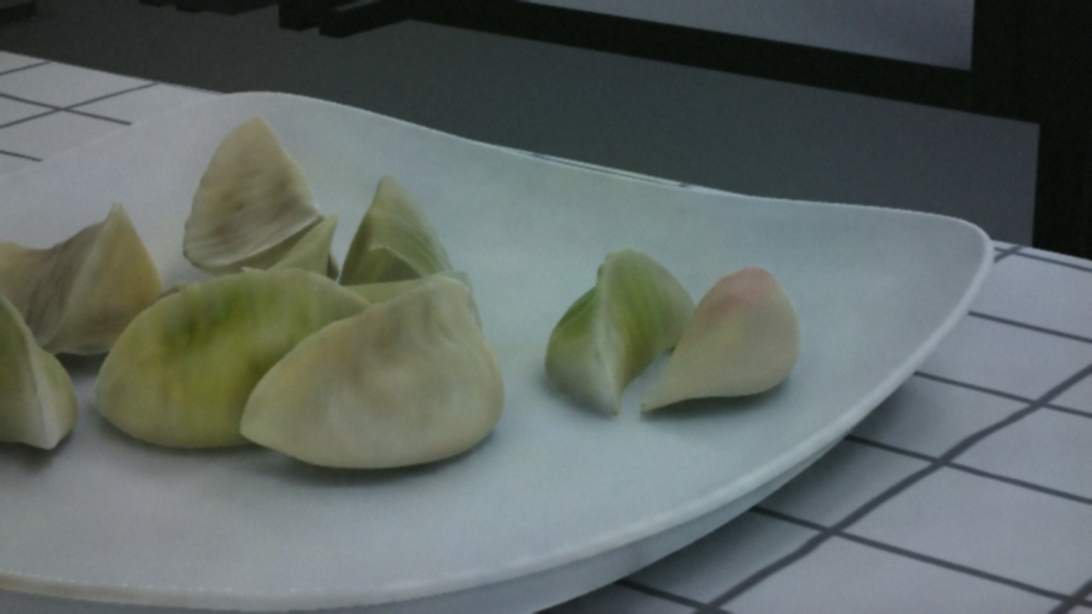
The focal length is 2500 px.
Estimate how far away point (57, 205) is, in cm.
58.4
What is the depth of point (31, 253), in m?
0.524
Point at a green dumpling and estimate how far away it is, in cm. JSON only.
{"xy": [609, 329], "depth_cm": 47.5}
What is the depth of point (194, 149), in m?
0.609
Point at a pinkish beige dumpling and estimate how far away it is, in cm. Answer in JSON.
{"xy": [738, 344], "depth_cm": 46.8}
